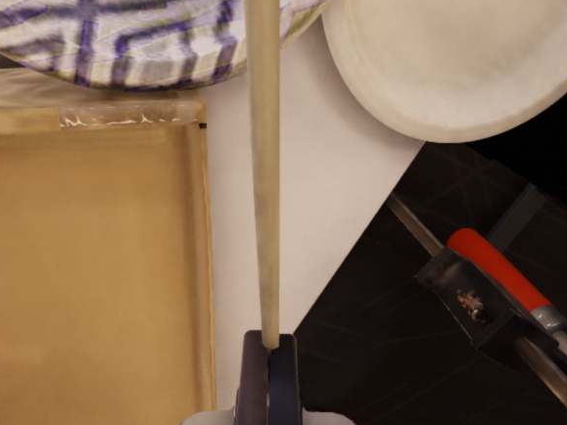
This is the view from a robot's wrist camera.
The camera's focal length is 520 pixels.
farther from camera: the wooden chopstick at pixel (x=264, y=108) than point (x=330, y=91)? Write 1 for yes and 0 for no.
=> 0
From the wooden chopstick at pixel (x=264, y=108), how far is point (x=301, y=156)?
=> 15.5 centimeters
what is distance of point (x=13, y=340) to the camera
=> 24.2 centimeters
How far back from the lens is point (x=267, y=140)?
=> 9.0 centimeters
Is point (x=232, y=126) located more distant from the camera compared to point (x=371, y=214)? Write 1 for yes and 0 for no.
=> 0
I need the actual distance from point (x=371, y=214) to point (x=267, y=140), not the on-screen one.
=> 18.6 centimeters
So how far away from us is point (x=301, y=156) in this picture?
=> 24.0 centimeters
how far away is point (x=288, y=207) from the camera in this shot
=> 25.2 centimeters
